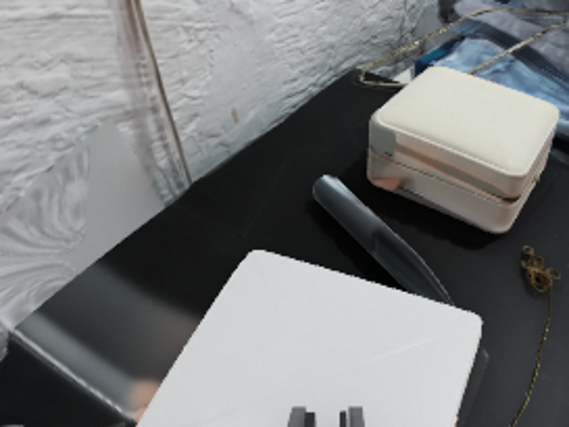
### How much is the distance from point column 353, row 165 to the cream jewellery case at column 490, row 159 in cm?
10.3 centimetres.

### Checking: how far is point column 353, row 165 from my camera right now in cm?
34.5 centimetres.

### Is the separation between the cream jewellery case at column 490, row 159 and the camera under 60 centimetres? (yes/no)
Yes.

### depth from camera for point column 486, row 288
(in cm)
26.0 centimetres.

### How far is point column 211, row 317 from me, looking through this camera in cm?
21.7 centimetres.

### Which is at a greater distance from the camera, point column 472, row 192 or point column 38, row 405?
Point column 472, row 192.

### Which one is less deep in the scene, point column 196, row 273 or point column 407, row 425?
Point column 407, row 425.

